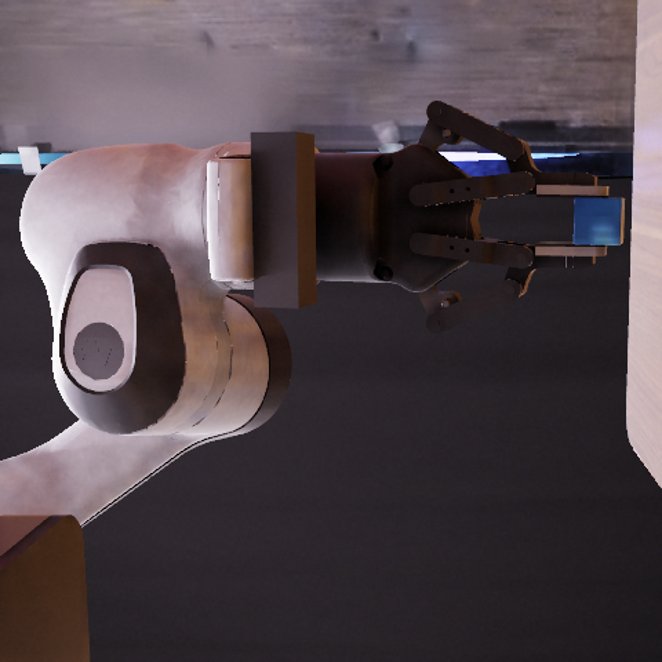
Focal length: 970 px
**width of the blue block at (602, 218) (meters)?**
0.027

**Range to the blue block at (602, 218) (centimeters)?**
52.0

